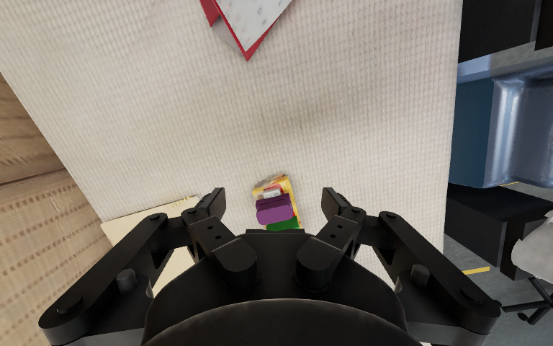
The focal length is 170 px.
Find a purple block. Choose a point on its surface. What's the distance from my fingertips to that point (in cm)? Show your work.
Where the fingertips would meet: at (273, 195), depth ≈ 15.5 cm
Purple block: at (271, 213), depth ≈ 28.0 cm
Forward = object depth - fingertip depth = 28.0 - 15.5 = 12.5 cm
Right of the fingertips ≈ -0.7 cm
Down from the fingertips ≈ 4.8 cm
Total distance = √(forward² + right² + down²) = √(12.5² + (-0.7)² + 4.8²) = 13.4 cm
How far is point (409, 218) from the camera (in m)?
0.37
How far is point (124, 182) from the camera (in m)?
0.33
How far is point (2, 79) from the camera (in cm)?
47.6
